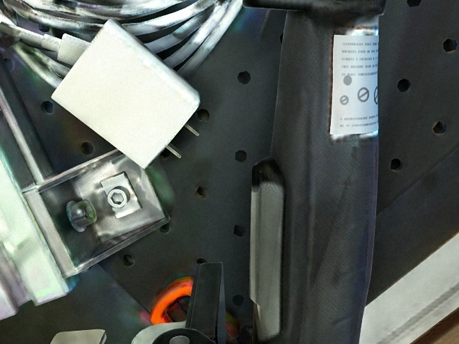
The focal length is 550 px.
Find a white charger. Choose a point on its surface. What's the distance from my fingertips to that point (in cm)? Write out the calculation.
Where the fingertips would meet: pixel (348, 272), depth ≈ 16.9 cm
White charger: pixel (114, 89), depth ≈ 21.5 cm
Forward = object depth − fingertip depth = 21.5 − 16.9 = 4.6 cm
Right of the fingertips ≈ -8.4 cm
Down from the fingertips ≈ -6.4 cm
Distance = √(forward² + right² + down²) = √(4.6² + (-8.4)² + (-6.4)²) = 11.5 cm
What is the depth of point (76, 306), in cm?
28.5
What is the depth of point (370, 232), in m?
0.222
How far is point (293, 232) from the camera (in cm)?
21.4
